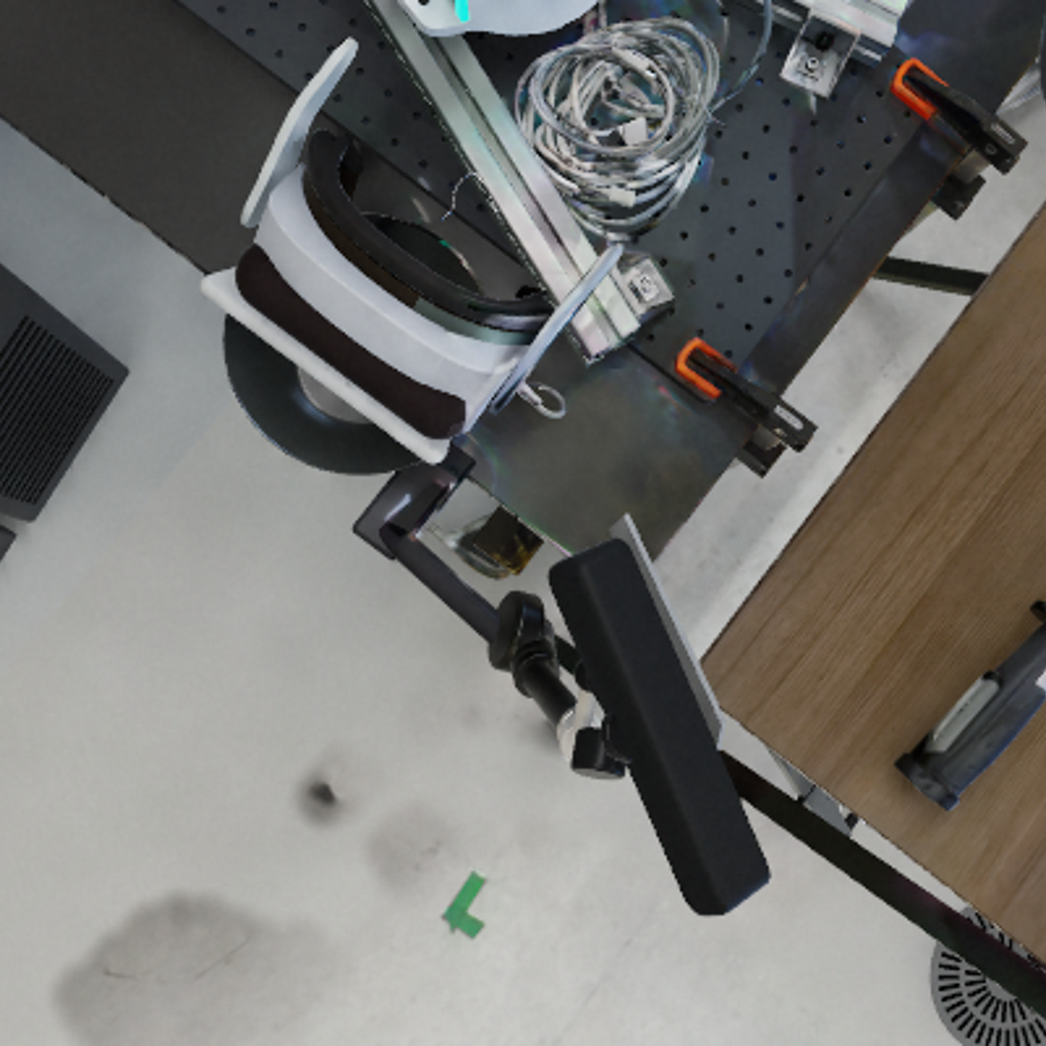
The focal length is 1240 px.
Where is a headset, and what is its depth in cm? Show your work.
Pixel: (414, 370)
Endpoints: (267, 158), (538, 363)
Span in pixels = √((538 - 267)² + (363 - 158)²) = 340 px
True span ≈ 20.3 cm
Depth = focal length · true span / span in pixels = 1240 · 20.3 / 340 = 74.0 cm
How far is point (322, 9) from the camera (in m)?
0.87
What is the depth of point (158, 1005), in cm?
154.7
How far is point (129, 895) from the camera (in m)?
1.55
